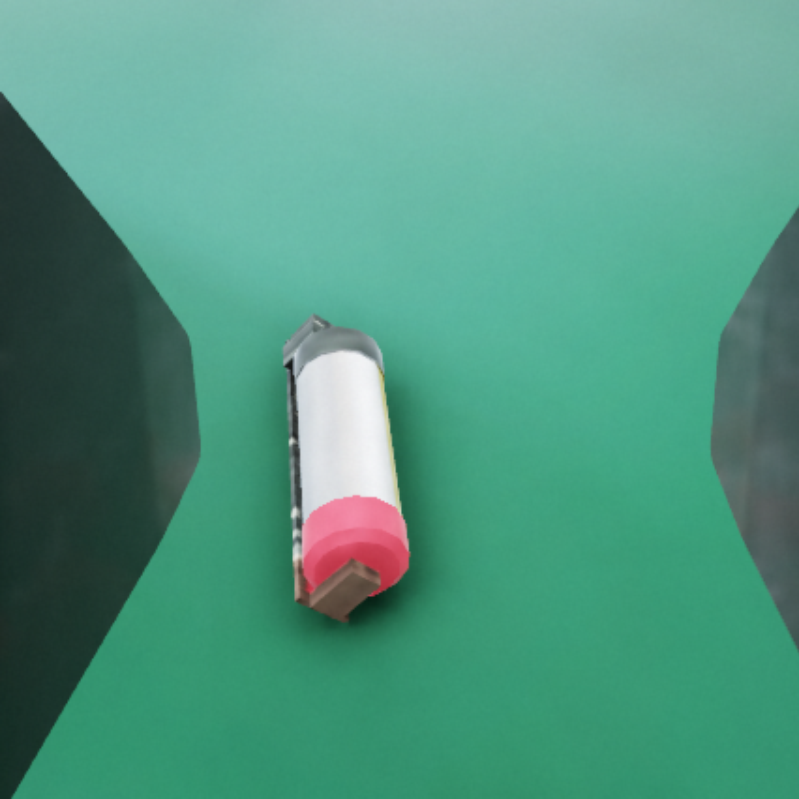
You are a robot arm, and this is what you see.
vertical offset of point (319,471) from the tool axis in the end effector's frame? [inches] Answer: down 2.1
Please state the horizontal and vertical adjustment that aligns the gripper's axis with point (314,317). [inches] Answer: left 1.2 and down 1.7
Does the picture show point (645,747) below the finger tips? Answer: yes
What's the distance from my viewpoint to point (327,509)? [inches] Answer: 7.3
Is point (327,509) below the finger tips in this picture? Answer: yes
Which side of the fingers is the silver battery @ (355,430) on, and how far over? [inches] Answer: left 0.8
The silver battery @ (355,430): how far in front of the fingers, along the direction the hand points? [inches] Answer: 3.5
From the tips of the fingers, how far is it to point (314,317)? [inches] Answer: 5.4
